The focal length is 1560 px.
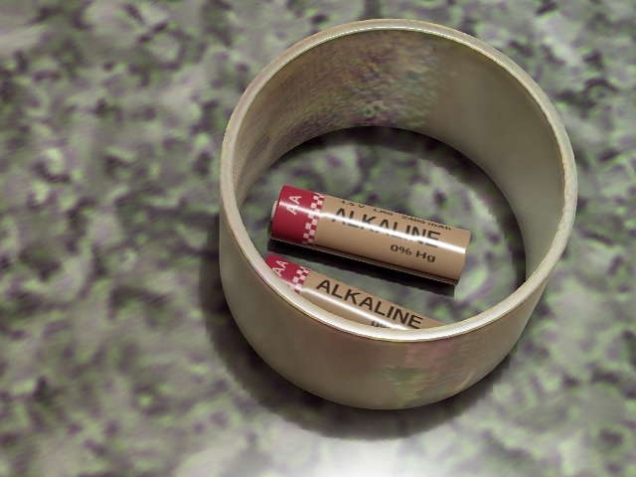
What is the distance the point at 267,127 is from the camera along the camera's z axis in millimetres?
388

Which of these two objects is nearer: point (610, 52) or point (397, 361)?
point (397, 361)

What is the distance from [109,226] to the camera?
402 mm

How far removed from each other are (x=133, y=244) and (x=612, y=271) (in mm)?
124

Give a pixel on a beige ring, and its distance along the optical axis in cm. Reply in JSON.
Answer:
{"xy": [347, 82], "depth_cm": 39.4}

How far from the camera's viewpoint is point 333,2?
0.43 metres

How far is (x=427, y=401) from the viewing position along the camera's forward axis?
1.263 ft

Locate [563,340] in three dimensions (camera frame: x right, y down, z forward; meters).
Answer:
(0.062, 0.026, 0.396)

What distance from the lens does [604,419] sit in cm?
38.9

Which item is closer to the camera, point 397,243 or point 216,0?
point 397,243

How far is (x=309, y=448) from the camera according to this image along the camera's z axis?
0.38 metres

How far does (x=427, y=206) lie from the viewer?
409 millimetres

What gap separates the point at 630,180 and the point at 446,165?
0.05 m

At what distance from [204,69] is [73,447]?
11.0cm

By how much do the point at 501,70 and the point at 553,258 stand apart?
0.165 ft

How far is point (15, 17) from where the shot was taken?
0.42m

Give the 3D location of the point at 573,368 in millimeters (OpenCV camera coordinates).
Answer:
(64, 33, 394)

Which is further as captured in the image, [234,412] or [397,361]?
[234,412]
